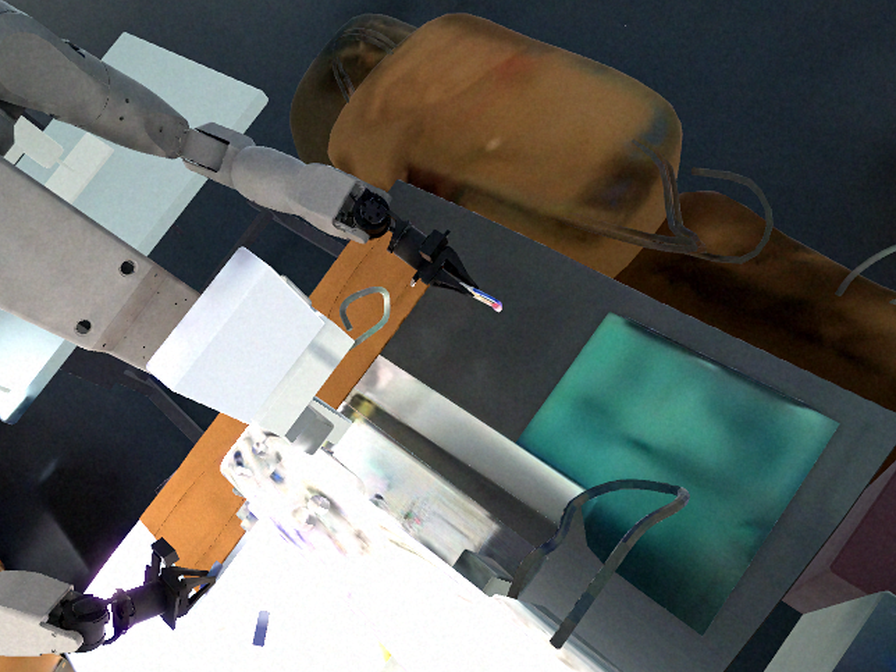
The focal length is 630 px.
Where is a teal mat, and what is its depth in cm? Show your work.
Pixel: (714, 418)
Edges: (554, 388), (771, 529)
Size in pixels = √((771 - 554)² + (529 - 388)²) = 259 px
Real size ≈ 37.6 cm
Depth = focal length × real size / size in pixels = 630 × 37.6 / 259 = 91.5 cm
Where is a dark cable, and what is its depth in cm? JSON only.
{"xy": [566, 515], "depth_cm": 84.1}
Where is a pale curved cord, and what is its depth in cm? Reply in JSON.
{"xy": [849, 278], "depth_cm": 130.1}
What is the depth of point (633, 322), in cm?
105.0
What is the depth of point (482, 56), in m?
1.63
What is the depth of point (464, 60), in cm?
164.5
